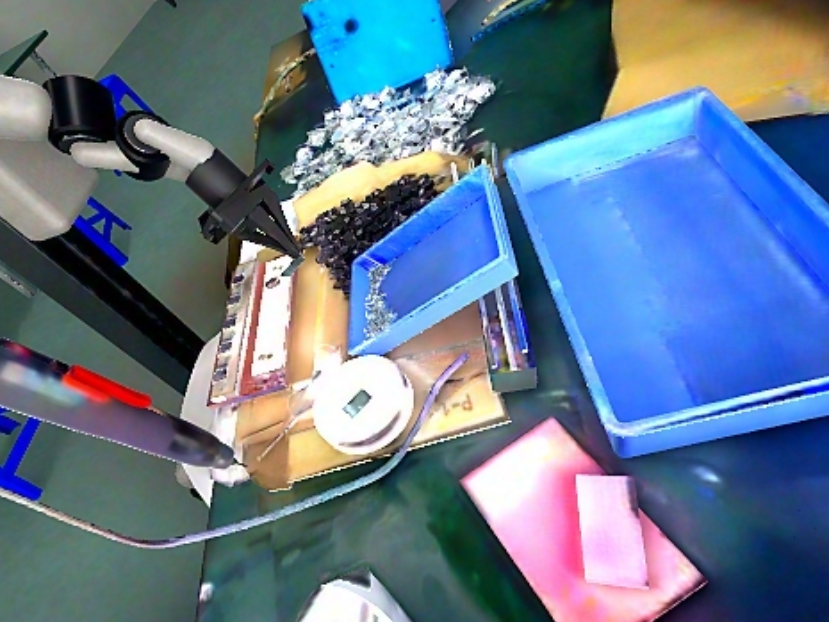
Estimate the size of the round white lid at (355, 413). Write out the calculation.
Real span ≈ 10.8 cm
Opposite edges: (328, 440), (401, 368)
Span in pixels = √((401 − 328)² + (440 − 368)²) = 103 px
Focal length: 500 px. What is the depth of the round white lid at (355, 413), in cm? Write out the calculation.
Depth = focal length × real span ÷ span in pixels = 500 × 10.8 ÷ 103 = 52.4 cm
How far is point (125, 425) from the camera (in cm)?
39.4
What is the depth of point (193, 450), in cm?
45.4
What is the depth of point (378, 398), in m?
0.523
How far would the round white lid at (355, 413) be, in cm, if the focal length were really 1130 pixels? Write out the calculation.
Depth = focal length × real span ÷ span in pixels = 1130 × 10.8 ÷ 103 = 118.5 cm
